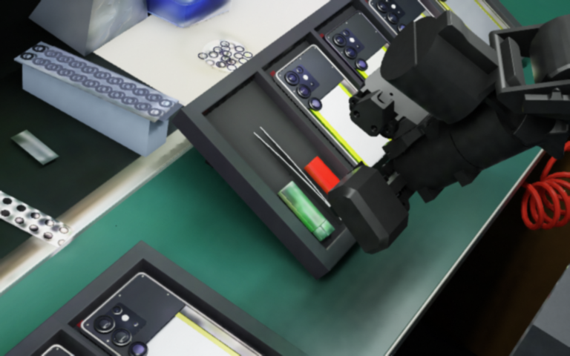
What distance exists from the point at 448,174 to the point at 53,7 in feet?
1.757

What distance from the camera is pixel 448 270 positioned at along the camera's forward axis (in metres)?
0.906

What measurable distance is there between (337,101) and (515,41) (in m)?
0.304

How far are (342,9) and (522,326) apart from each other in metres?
0.795

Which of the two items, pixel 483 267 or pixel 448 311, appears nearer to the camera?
pixel 483 267

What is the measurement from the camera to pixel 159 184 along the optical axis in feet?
2.997

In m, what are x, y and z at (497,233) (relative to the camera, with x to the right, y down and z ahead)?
(0.357, 0.094, 1.498)

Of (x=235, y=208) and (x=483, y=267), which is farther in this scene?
(x=483, y=267)

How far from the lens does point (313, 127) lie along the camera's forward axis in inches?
35.91

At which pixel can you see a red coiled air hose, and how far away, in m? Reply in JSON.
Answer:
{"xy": [542, 216], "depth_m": 1.088}

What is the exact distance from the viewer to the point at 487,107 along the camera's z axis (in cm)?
66.3

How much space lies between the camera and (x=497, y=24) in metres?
1.156

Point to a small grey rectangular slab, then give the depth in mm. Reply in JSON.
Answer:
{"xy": [32, 147], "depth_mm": 900}

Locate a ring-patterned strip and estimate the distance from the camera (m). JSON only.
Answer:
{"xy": [107, 85], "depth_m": 0.912}

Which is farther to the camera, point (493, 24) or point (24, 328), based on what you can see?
point (493, 24)

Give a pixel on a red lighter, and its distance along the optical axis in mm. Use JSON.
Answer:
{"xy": [329, 179], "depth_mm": 895}

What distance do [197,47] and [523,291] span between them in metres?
0.773

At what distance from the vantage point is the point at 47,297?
2.596ft

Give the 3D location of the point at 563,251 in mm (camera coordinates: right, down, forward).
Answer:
(449, 118, 1438)

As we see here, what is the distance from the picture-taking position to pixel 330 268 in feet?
2.765

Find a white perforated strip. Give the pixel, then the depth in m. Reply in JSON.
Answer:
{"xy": [19, 211], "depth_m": 0.842}

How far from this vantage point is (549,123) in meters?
0.667
